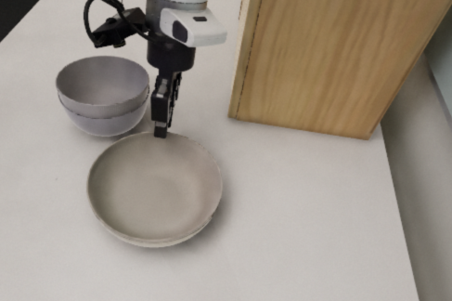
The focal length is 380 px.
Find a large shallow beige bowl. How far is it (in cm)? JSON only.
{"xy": [181, 181], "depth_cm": 67.1}
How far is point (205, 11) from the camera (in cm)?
54.1
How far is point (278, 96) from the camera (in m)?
0.744
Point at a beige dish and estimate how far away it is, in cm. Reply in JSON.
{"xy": [150, 244], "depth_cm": 55.7}
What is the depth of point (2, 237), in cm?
58.7
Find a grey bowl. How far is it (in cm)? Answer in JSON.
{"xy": [96, 87], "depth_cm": 78.1}
